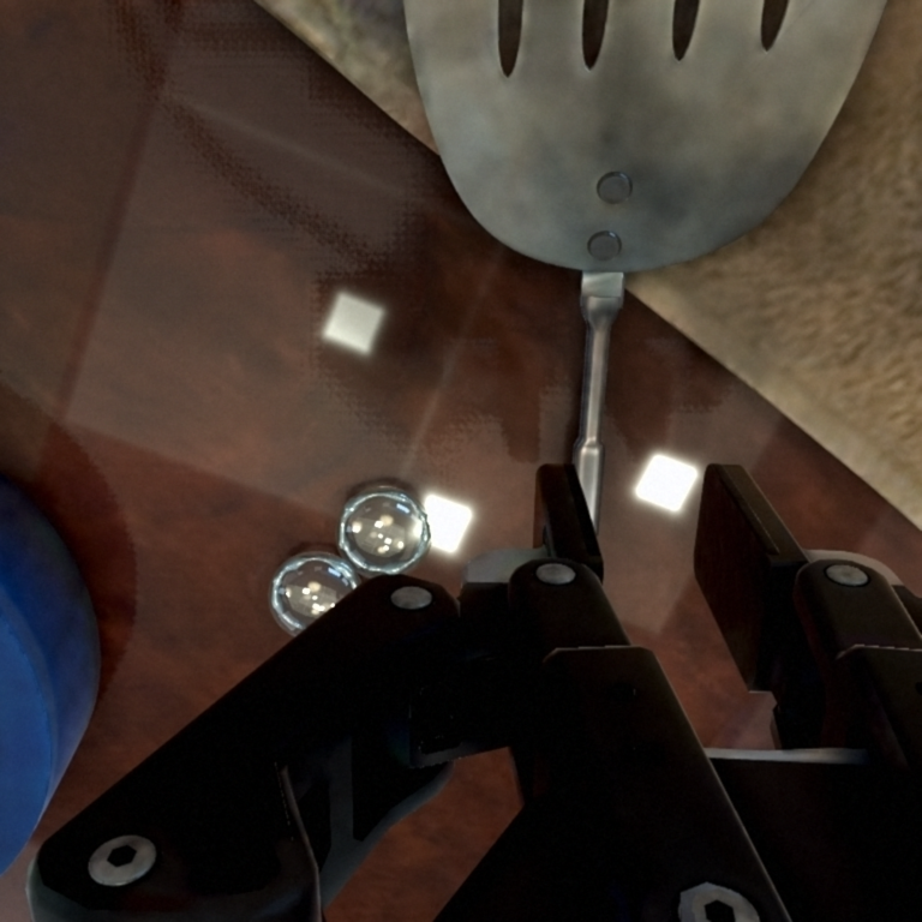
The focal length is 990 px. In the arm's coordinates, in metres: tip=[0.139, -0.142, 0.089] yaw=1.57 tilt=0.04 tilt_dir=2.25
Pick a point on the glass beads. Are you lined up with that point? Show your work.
Glass beads: pixel (396, 540)
Spot straight below the gripper: (611, 458)
Gap right in the image: about -0.042 m
Gap up in the image: about -0.013 m
Image right, in the arm's axes = (cos(yaw), sin(yaw)) = (cos(1.57), sin(1.57)) = (0.001, 1.000)
Image up, in the arm's axes = (-sin(yaw), cos(yaw)) = (-1.000, 0.001)
Move = gap right * image right + gap up * image up = -0.042 * (0.001, 1.000) + (-0.013) * (-1.000, 0.001) = (0.013, -0.042) m
Target = tip + move = (0.139, -0.142) + (0.013, -0.042) = (0.152, -0.184) m
Distance to move = sqrt(0.013^2 + (-0.042)^2) = 0.044 m
Lined up (within 0.02 m)? 0.044 >= 0.02, so no
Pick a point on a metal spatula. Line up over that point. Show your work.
Metal spatula: pixel (618, 191)
Spot straight below the gripper: (611, 458)
Gap right in the image: about -0.005 m
Gap up in the image: about 0.052 m
Image right, in the arm's axes = (cos(yaw), sin(yaw)) = (cos(1.57), sin(1.57)) = (0.001, 1.000)
Image up, in the arm's axes = (-sin(yaw), cos(yaw)) = (-1.000, 0.001)
Move = gap right * image right + gap up * image up = -0.005 * (0.001, 1.000) + 0.052 * (-1.000, 0.001) = (-0.052, -0.005) m
Target = tip + move = (0.139, -0.142) + (-0.052, -0.005) = (0.087, -0.147) m
Distance to move = sqrt((-0.052)^2 + (-0.005)^2) = 0.052 m
Lined up before the move (within 0.02 m)? 0.052 >= 0.02, so no
